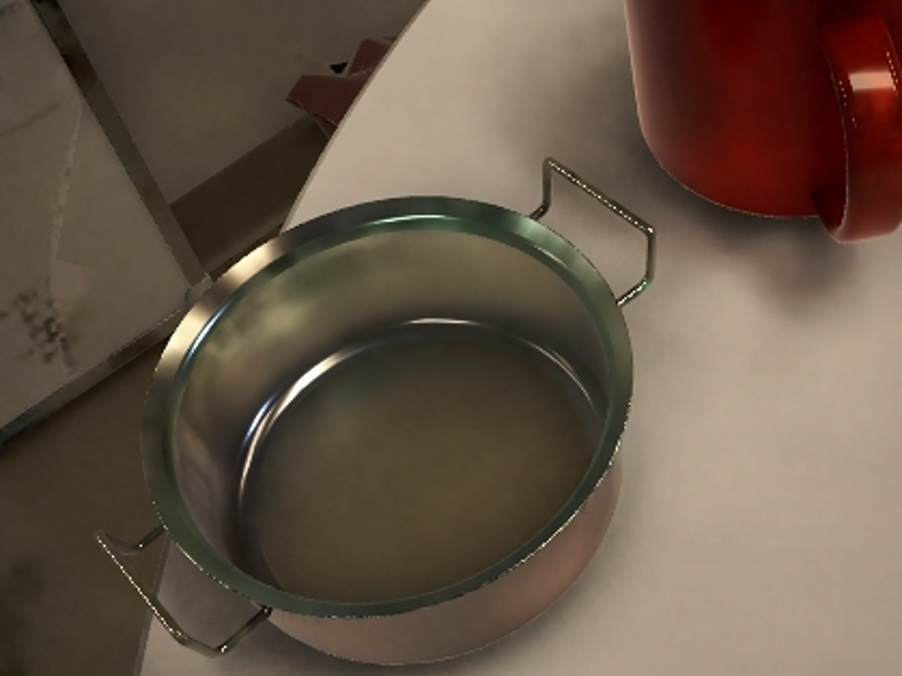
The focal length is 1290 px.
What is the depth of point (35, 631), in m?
1.138
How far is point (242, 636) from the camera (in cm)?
24.1
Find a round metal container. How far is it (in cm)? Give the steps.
Position in the image: (345, 371)
Edges: (334, 656), (409, 196)
Size in pixels = sqrt((409 - 334)^2 + (656 - 196)^2) = 466 px
True size: about 10.0 cm
Distance = focal length * true size / size in pixels = 1290 * 10.0 / 466 = 27.7 cm
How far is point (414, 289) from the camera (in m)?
0.303
